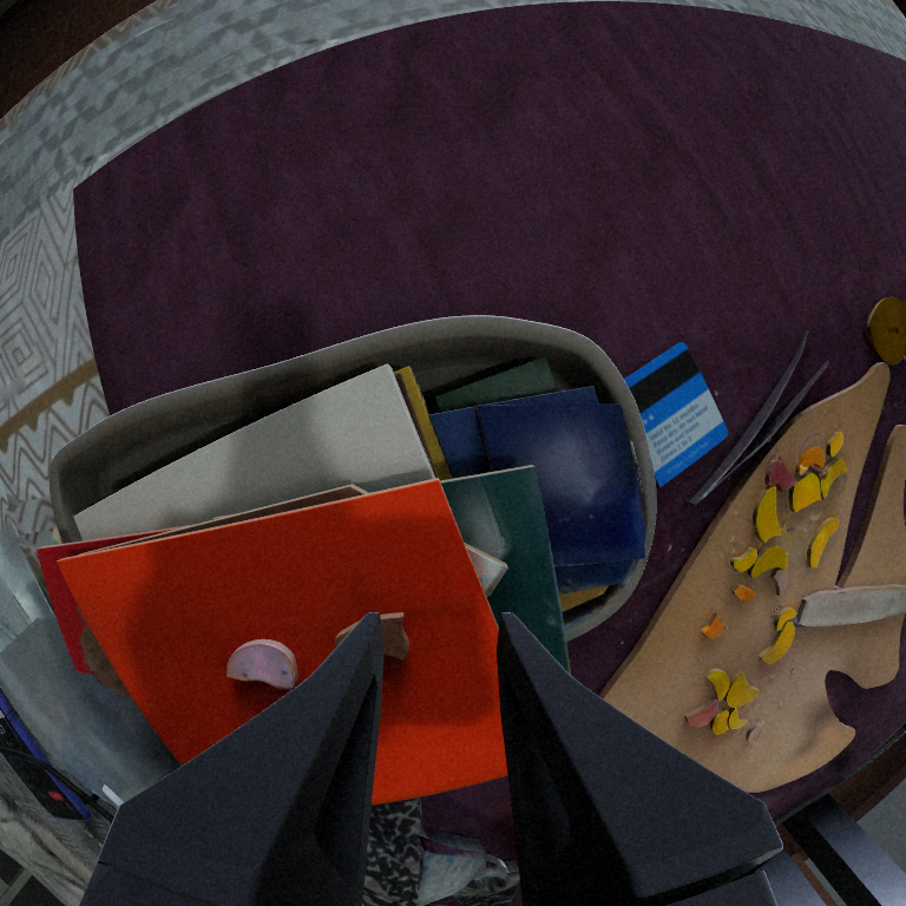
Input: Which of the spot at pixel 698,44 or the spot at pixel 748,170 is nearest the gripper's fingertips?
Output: the spot at pixel 748,170
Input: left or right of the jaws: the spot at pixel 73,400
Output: left
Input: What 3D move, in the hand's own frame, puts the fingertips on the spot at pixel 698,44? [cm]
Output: right: 17.1 cm; up: 26.1 cm; forward: 18.7 cm
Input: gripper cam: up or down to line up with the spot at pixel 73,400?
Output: up
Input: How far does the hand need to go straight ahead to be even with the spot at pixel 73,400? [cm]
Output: 11.4 cm
